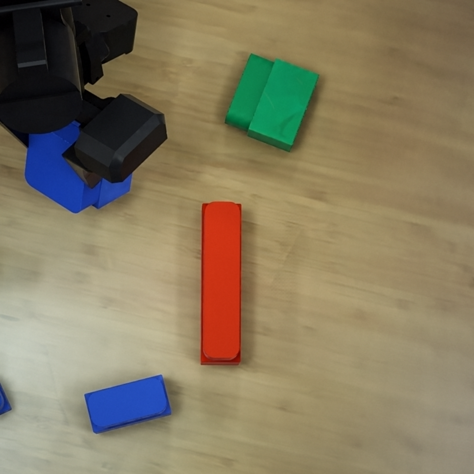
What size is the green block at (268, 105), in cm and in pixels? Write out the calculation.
Actual size ~ 6.7 cm
Endpoints: (256, 139), (286, 61)
Size in pixels = sqrt((286 - 256)**2 + (139 - 61)**2) = 84 px
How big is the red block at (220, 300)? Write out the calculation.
Actual size ~ 12.9 cm
Endpoints: (220, 365), (221, 201)
Size in pixels = sqrt((221 - 220)**2 + (365 - 201)**2) = 164 px
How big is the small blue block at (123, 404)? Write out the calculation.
Actual size ~ 6.2 cm
Endpoints: (88, 414), (167, 394)
Size in pixels = sqrt((167 - 88)**2 + (414 - 394)**2) = 81 px
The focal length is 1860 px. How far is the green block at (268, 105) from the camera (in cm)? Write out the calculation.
Depth = focal length * actual size / size in pixels = 1860 * 6.7 / 84 = 148.4 cm
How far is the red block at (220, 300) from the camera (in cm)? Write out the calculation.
Depth = focal length * actual size / size in pixels = 1860 * 12.9 / 164 = 146.3 cm
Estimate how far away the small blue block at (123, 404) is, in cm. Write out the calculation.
Depth = focal length * actual size / size in pixels = 1860 * 6.2 / 81 = 142.4 cm
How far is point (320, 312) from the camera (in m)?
1.511
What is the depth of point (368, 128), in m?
1.532
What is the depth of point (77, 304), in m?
1.505
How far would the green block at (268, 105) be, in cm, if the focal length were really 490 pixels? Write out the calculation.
Depth = focal length * actual size / size in pixels = 490 * 6.7 / 84 = 39.1 cm
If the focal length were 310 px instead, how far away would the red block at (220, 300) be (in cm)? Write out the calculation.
Depth = focal length * actual size / size in pixels = 310 * 12.9 / 164 = 24.4 cm
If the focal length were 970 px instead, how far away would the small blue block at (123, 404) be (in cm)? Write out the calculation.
Depth = focal length * actual size / size in pixels = 970 * 6.2 / 81 = 74.2 cm
